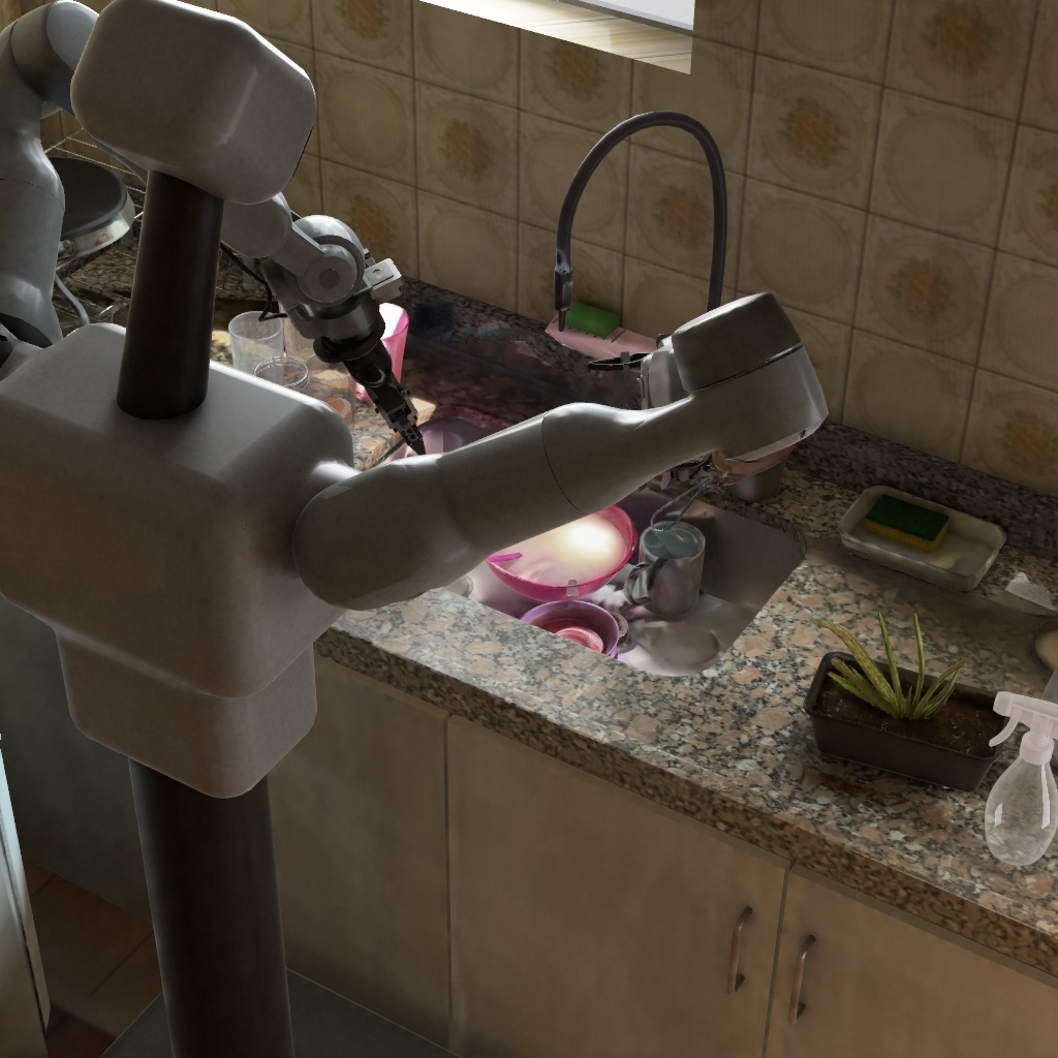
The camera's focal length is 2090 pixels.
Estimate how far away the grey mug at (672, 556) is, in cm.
250.4
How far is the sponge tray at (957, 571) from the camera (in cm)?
242.9
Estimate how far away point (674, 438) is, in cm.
156.4
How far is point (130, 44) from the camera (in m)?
1.544
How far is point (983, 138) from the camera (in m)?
2.192
